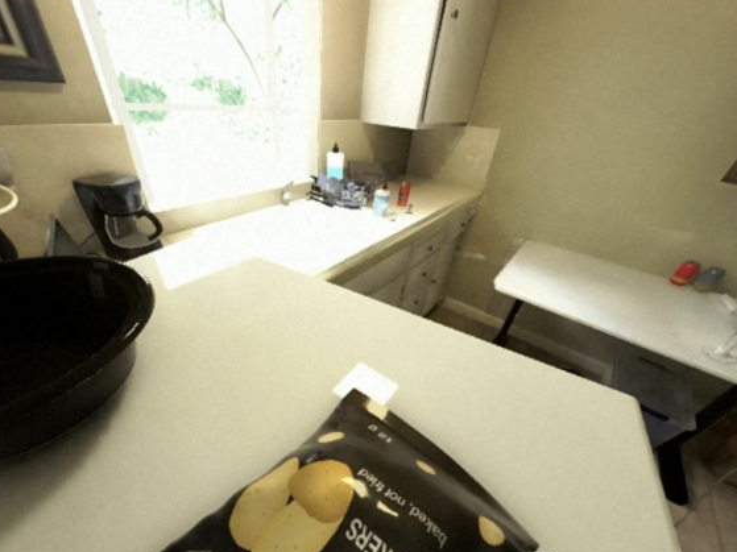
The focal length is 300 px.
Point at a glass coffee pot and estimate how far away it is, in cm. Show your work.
Location: (124, 228)
Endpoints: (106, 231), (160, 223)
Span in the image = √((160 − 106)² + (231 − 223)²) = 55 px
Real span ≈ 16.3 cm
Distance = focal length × real span / span in the image = 300 × 16.3 / 55 = 88.9 cm
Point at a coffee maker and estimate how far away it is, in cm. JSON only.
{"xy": [123, 196], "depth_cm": 84.8}
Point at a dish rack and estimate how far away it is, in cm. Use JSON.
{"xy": [359, 193], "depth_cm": 160.4}
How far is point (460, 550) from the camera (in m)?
0.12
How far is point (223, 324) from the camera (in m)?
0.28
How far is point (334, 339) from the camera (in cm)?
27.1
